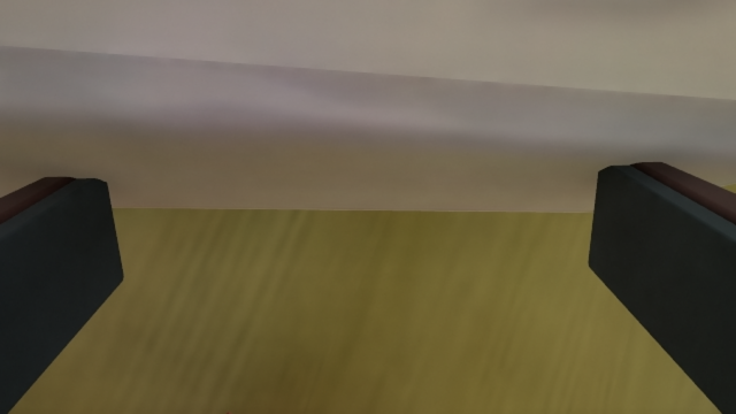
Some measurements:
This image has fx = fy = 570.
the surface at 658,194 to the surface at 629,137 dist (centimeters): 1.0
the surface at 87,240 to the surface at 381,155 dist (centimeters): 4.7
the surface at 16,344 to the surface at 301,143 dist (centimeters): 4.2
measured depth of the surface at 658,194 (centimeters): 7.6
